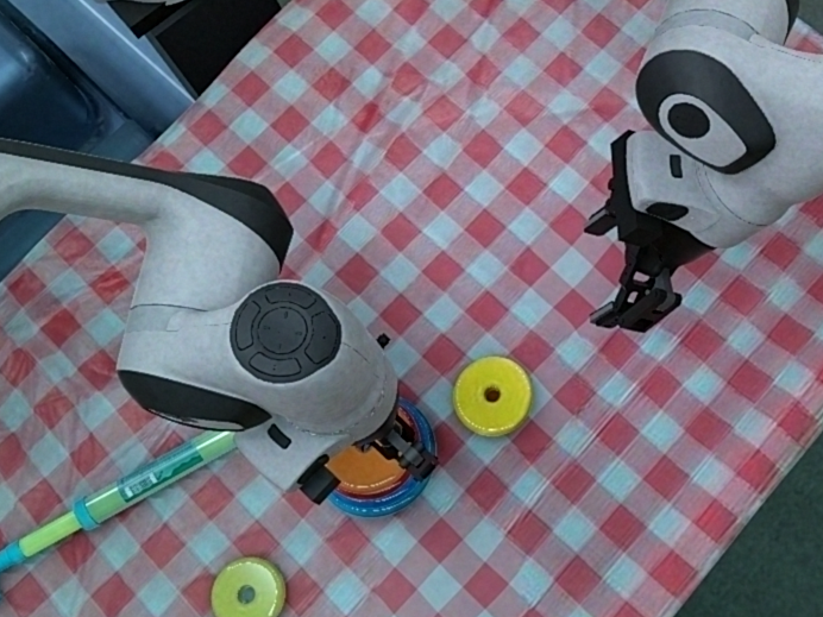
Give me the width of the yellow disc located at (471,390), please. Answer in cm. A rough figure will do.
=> approx. 7 cm
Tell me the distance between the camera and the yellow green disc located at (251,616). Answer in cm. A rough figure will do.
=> approx. 109 cm
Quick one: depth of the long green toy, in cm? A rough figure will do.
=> approx. 113 cm
